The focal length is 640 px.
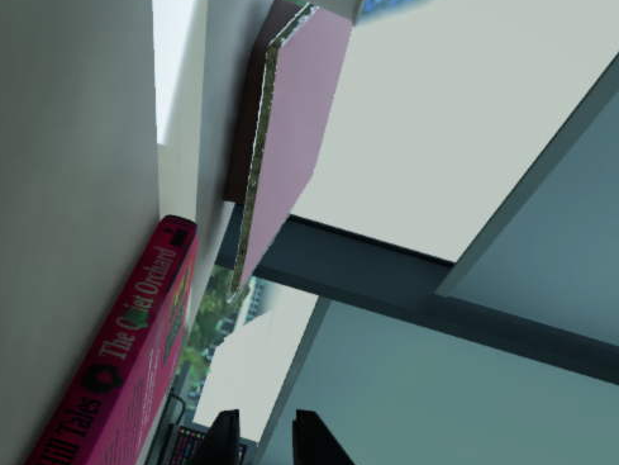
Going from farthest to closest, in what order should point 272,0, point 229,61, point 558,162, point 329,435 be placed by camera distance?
point 558,162, point 272,0, point 229,61, point 329,435

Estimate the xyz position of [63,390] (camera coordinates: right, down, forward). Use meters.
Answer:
(-0.124, 0.080, 0.312)

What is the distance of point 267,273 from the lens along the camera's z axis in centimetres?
176.9

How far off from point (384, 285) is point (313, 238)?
0.769ft

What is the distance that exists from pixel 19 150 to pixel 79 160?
0.054 m

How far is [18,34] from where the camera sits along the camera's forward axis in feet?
0.557

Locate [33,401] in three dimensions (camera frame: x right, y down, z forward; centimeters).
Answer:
(-12.0, 7.3, 26.9)

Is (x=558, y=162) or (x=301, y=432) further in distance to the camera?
(x=558, y=162)

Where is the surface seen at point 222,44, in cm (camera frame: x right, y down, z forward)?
(-6.5, -13.8, 47.5)

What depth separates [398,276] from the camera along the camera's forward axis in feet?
5.909

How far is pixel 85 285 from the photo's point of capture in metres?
0.298

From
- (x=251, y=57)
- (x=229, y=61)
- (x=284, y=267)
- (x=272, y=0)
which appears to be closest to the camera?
(x=229, y=61)

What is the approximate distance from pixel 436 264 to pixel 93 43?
1.676 m

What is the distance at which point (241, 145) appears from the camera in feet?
2.322

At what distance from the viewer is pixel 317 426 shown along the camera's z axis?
0.334ft

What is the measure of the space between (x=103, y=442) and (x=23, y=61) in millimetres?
202

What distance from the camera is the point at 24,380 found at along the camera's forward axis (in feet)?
0.822

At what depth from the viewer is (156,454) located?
146.5 centimetres

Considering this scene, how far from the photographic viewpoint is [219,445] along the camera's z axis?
97mm

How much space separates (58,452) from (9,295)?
108mm

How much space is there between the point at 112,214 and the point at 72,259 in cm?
4.6

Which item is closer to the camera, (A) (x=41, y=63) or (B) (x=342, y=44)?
(A) (x=41, y=63)

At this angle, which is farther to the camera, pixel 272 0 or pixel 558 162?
pixel 558 162
